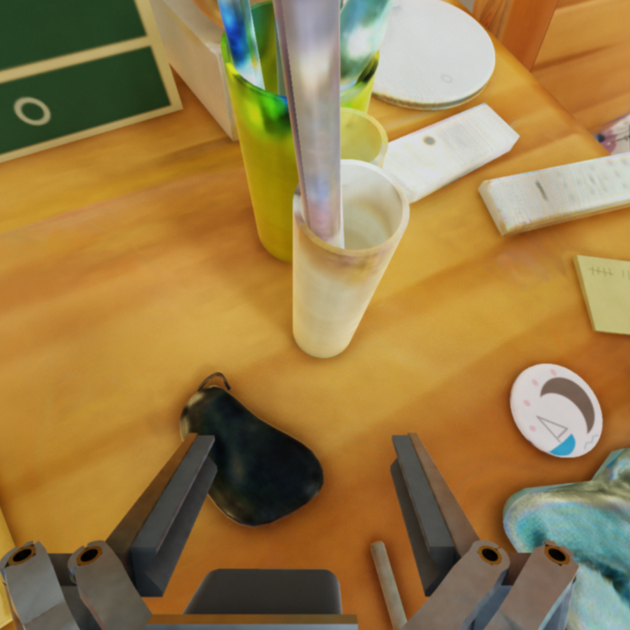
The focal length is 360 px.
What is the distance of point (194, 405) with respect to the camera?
199 mm

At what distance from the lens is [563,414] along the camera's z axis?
21.5 centimetres

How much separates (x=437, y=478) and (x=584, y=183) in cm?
27.6

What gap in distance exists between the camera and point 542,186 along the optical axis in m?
0.278

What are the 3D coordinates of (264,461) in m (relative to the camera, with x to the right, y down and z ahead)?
(-0.026, 0.076, 0.187)

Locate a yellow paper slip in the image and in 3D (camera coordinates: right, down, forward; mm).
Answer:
(619,289), at (221, -18, 256)

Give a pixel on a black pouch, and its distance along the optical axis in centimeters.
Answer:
(258, 467), 18.6 centimeters

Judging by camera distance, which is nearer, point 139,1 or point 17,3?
point 17,3

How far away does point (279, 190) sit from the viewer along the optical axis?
18.5 cm

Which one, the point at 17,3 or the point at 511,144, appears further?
the point at 511,144

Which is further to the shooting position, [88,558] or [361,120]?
[361,120]

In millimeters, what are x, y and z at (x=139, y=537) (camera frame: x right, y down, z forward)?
(-54, 69, 112)

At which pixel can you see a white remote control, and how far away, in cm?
(413, 155), 27.6 cm

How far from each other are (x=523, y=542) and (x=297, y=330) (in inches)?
6.39

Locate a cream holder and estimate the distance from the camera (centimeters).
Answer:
[318, 272], 12.8 centimeters

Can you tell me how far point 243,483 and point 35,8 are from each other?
0.289 meters

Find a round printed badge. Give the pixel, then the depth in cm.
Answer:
[563, 423], 21.3 cm

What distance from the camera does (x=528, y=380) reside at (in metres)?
0.224

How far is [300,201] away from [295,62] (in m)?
0.053

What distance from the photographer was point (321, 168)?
0.300 feet

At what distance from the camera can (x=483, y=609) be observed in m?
0.095

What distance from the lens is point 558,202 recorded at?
0.897 ft
